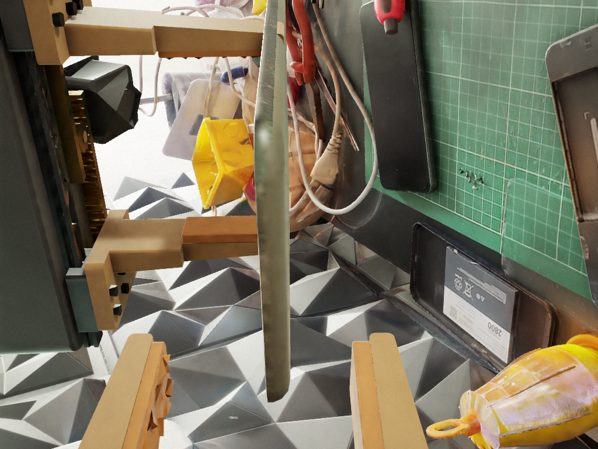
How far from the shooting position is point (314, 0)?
0.605 metres

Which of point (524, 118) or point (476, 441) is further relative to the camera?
point (524, 118)

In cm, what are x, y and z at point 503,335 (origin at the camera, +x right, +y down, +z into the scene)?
(14.3, 7.8, 45.5)

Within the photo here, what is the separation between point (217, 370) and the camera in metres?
0.485

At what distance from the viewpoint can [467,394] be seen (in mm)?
355

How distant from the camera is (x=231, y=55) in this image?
0.184 m

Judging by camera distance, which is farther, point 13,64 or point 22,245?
point 22,245

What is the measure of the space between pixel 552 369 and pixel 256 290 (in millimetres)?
320

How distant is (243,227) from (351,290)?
1.263 ft

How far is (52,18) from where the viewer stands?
0.166 metres

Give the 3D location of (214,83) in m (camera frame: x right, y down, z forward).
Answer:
(-0.100, -0.167, 0.771)

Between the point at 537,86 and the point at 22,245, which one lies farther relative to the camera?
the point at 537,86

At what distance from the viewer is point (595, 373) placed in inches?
13.94

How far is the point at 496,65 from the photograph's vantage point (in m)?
0.412

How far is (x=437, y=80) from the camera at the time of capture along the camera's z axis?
0.472 metres

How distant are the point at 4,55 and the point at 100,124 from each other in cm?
6.2

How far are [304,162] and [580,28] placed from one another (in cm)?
34.4
